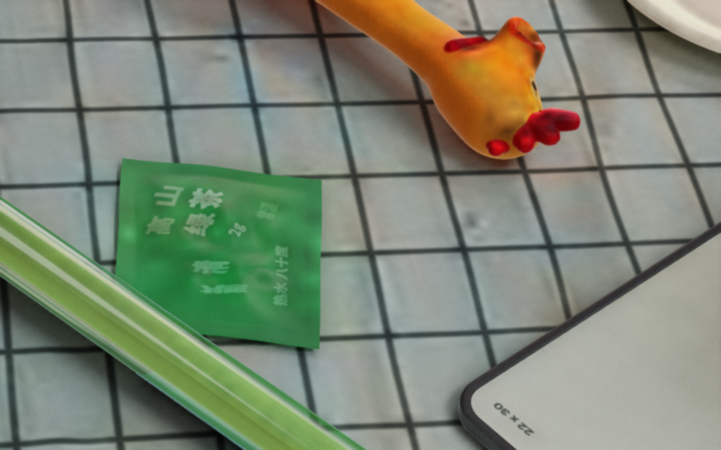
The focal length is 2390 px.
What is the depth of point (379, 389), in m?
0.936
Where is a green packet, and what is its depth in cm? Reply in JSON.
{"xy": [198, 252], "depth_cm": 97.0}
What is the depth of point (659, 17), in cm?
109.4
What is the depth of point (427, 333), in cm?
96.0
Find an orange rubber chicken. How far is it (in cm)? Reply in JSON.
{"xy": [496, 79], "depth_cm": 101.8}
